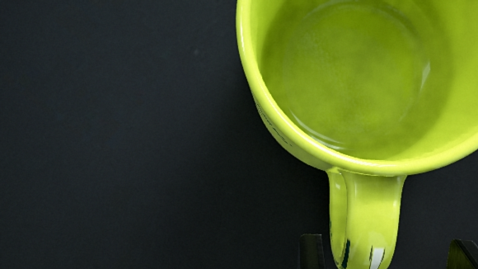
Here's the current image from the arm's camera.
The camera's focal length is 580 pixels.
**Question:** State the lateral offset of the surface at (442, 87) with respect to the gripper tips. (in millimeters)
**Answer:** right by 35 millimeters

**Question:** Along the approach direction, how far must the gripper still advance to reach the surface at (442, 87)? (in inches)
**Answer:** around 3.3 inches

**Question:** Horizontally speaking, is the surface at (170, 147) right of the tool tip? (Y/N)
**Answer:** N

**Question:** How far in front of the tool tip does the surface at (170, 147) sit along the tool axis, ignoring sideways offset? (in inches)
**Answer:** around 3.5 inches

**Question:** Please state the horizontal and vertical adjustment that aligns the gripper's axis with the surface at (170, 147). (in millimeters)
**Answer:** left by 81 millimeters, up by 14 millimeters

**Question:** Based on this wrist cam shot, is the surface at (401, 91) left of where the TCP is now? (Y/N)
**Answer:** N

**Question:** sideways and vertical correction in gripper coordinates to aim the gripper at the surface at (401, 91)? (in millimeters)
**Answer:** right by 19 millimeters, up by 39 millimeters

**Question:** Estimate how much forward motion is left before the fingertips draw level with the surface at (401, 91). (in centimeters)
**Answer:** around 9.0 centimeters

